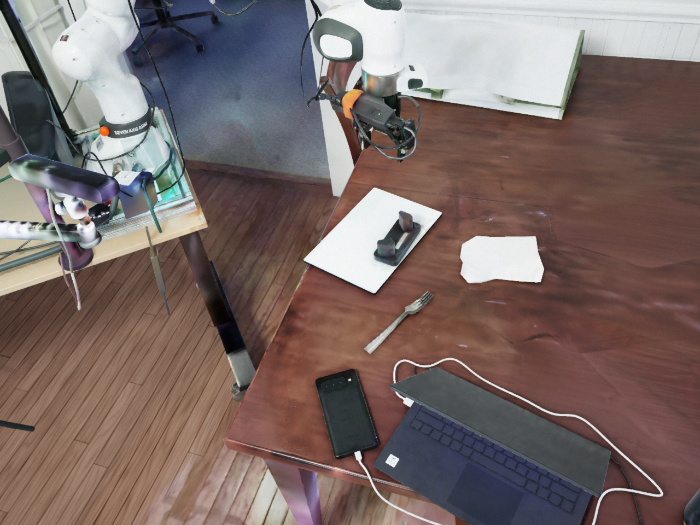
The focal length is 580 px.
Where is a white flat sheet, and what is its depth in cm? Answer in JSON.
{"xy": [493, 254], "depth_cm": 131.7}
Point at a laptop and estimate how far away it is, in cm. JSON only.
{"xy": [555, 469], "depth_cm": 80.4}
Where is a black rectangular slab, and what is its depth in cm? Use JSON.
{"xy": [350, 421], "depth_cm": 105.7}
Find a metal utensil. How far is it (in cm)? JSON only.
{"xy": [374, 345], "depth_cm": 117.7}
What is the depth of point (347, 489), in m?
1.754
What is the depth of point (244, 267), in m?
2.429
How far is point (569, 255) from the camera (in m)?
1.299
